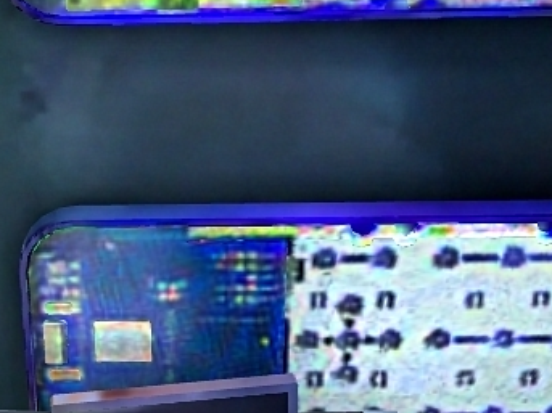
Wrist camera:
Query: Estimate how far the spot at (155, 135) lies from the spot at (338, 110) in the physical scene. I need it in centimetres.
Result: 3.1 cm
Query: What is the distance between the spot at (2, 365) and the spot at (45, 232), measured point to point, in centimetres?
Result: 3.5 cm
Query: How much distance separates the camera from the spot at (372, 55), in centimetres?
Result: 19.4 cm
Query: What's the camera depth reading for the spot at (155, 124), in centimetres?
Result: 19.6 cm
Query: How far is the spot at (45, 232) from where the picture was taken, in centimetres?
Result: 19.3 cm
